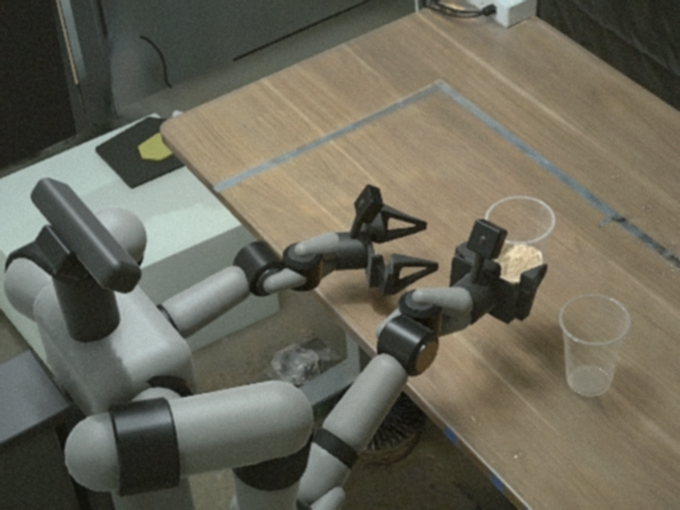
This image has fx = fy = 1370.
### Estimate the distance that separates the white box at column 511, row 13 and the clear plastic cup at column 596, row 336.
The distance separating the white box at column 511, row 13 and the clear plastic cup at column 596, row 336 is roughly 0.84 meters.

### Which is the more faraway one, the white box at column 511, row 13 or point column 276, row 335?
Depth comparison of the white box at column 511, row 13 and point column 276, row 335: the farther is point column 276, row 335.

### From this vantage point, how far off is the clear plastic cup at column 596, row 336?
The camera sees the clear plastic cup at column 596, row 336 at a depth of 1.91 meters.

